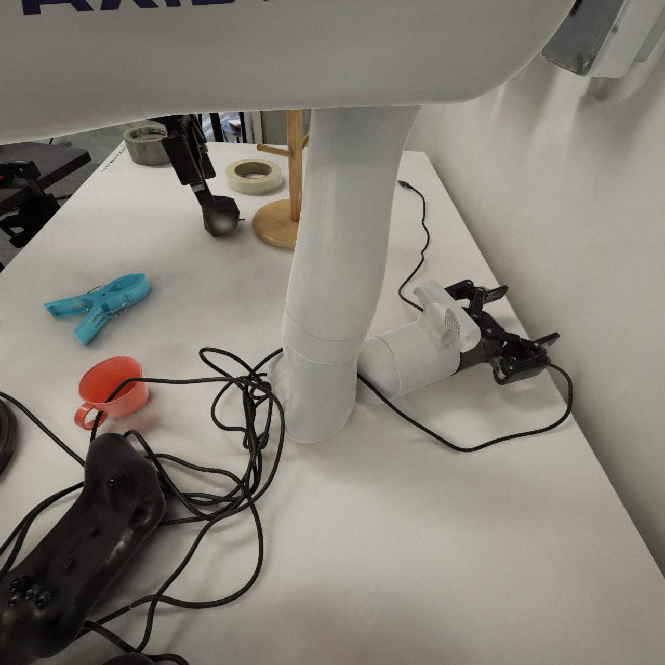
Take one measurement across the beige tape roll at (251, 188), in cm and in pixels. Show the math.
Actual span ≈ 11.2 cm
Edge pixels: (225, 176), (281, 176)
Span in the image = 281 - 225 = 56 px
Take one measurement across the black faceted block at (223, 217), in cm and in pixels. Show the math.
Actual span ≈ 6.7 cm
Edge pixels: (218, 195), (227, 234)
Span in the image = sqrt((227 - 218)^2 + (234 - 195)^2) = 40 px
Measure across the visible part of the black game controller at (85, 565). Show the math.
Actual span ≈ 6.3 cm
Edge pixels: (43, 538), (112, 582)
Span in the image = sqrt((112 - 43)^2 + (582 - 538)^2) = 82 px
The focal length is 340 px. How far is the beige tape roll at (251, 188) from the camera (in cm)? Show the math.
Distance = focal length * actual span / span in the image = 340 * 11.2 / 56 = 68.0 cm
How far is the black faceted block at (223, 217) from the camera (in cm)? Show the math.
Distance = focal length * actual span / span in the image = 340 * 6.7 / 40 = 57.0 cm
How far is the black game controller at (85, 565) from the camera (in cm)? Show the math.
Distance = focal length * actual span / span in the image = 340 * 6.3 / 82 = 26.1 cm
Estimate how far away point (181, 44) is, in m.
0.099
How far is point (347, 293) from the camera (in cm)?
22.7
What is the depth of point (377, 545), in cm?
29.9
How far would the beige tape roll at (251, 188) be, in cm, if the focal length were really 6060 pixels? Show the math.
Distance = focal length * actual span / span in the image = 6060 * 11.2 / 56 = 1212.0 cm
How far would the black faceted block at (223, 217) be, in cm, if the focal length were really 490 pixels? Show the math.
Distance = focal length * actual span / span in the image = 490 * 6.7 / 40 = 82.1 cm
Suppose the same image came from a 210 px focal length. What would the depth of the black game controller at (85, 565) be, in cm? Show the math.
Distance = focal length * actual span / span in the image = 210 * 6.3 / 82 = 16.1 cm
